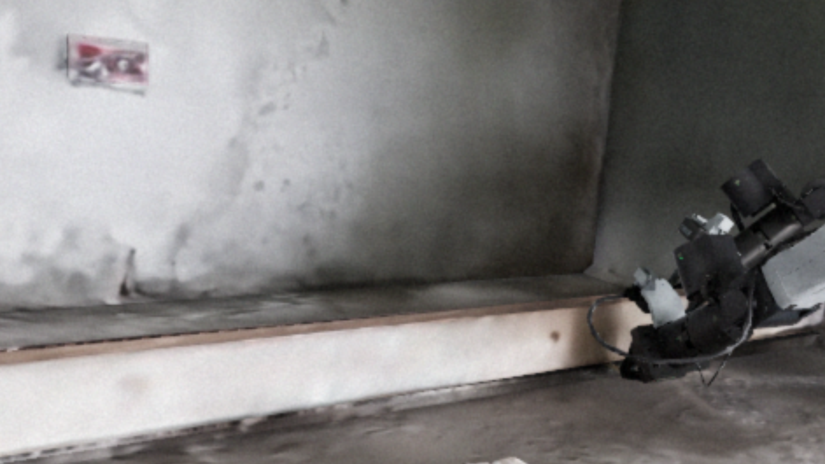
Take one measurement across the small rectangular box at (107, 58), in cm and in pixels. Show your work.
Actual size ≈ 6.4 cm
Edges: (106, 81), (109, 36)
Size in the image = √((109 − 106)² + (81 − 36)²) = 45 px
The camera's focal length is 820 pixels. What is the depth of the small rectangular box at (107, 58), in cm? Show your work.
Depth = focal length × actual size ÷ size in the image = 820 × 6.4 ÷ 45 = 116.6 cm
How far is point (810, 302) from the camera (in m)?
0.839
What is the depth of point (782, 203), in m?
1.174
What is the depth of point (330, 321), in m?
0.893
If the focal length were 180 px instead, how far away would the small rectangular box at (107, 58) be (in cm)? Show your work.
Depth = focal length × actual size ÷ size in the image = 180 × 6.4 ÷ 45 = 25.6 cm
